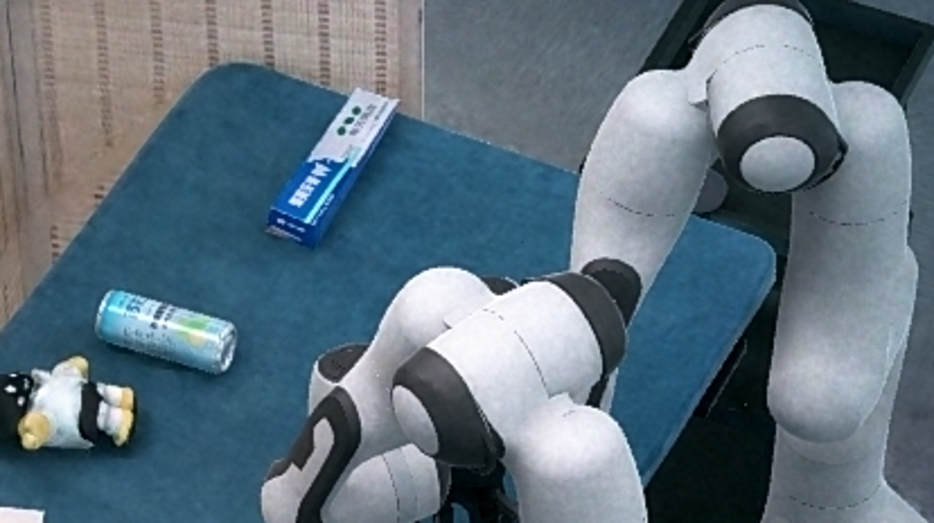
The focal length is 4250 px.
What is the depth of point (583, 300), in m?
3.665
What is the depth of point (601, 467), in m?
3.627
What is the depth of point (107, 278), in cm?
467.9
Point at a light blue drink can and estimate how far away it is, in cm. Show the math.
Location: (199, 346)
Opposite edges: (99, 312), (234, 351)
Size in the image = √((234 - 99)² + (351 - 312)²) = 141 px
Actual size ≈ 15.1 cm
Distance = focal length · actual size / size in the image = 4250 · 15.1 / 141 = 455.1 cm
